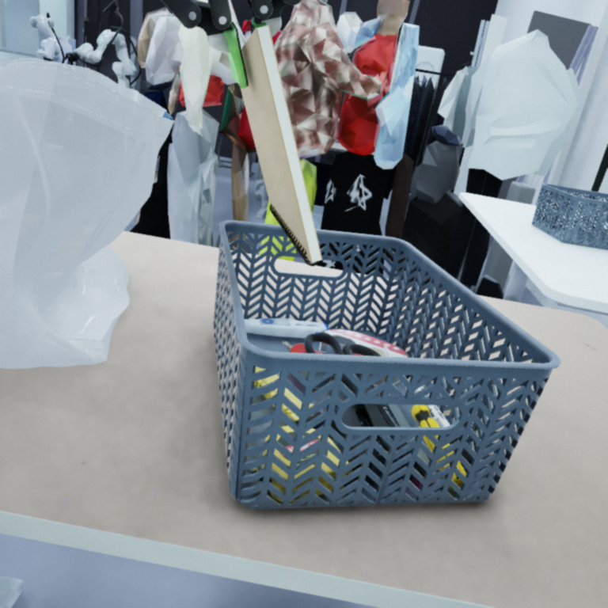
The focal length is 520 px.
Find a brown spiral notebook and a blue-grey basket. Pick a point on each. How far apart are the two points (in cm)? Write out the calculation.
Brown spiral notebook: at (269, 123), depth ≈ 33.7 cm
Blue-grey basket: at (242, 433), depth ≈ 32.6 cm
Gap in the image plane ≈ 20.0 cm
Depth gap = 33.7 - 32.6 = 1.1 cm
Total distance = sqrt(gap in the image plane^2 + depth gap^2) = sqrt(20.0^2 + 1.1^2) = 20.0 cm
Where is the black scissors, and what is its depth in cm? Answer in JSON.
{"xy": [324, 336], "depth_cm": 52.1}
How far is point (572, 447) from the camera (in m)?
0.48
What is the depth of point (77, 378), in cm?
46.0
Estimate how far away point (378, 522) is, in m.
0.36
